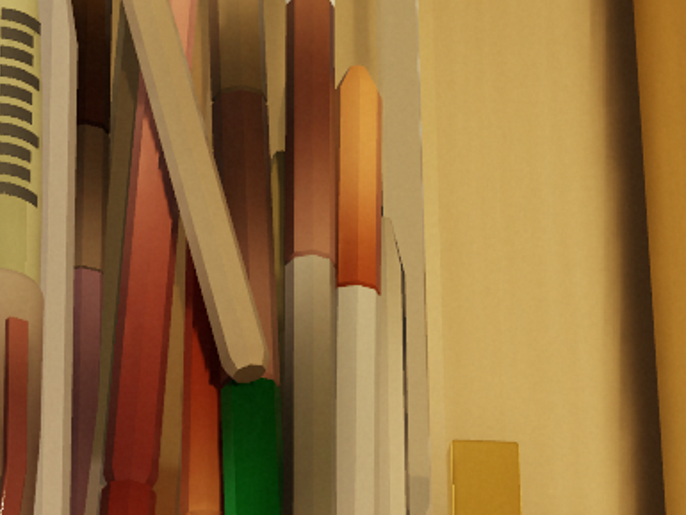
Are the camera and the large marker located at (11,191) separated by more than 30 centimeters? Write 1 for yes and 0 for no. 1
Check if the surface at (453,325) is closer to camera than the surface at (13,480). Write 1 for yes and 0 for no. 0
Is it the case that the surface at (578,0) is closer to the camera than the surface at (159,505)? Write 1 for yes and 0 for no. 0
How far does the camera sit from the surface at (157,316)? ~60.5 centimeters
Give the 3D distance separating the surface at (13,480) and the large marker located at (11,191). ~5.9 centimeters
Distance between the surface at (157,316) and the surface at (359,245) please ~4.1 centimeters
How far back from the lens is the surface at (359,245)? ~61.8 centimeters
